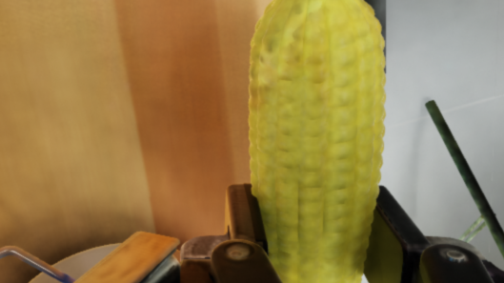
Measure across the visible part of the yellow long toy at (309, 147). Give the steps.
Physical span ≈ 3.2 cm
Edges: (249, 147), (383, 147)
Apparent span = 383 − 249 = 134 px
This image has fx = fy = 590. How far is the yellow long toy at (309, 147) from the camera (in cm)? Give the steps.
Distance = focal length × physical span ÷ apparent span = 590 × 3.2 ÷ 134 = 14.1 cm
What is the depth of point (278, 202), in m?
0.145
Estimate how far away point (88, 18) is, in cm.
17.3
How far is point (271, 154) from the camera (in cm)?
14.2
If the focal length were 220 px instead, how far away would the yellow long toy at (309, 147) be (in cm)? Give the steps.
Distance = focal length × physical span ÷ apparent span = 220 × 3.2 ÷ 134 = 5.3 cm
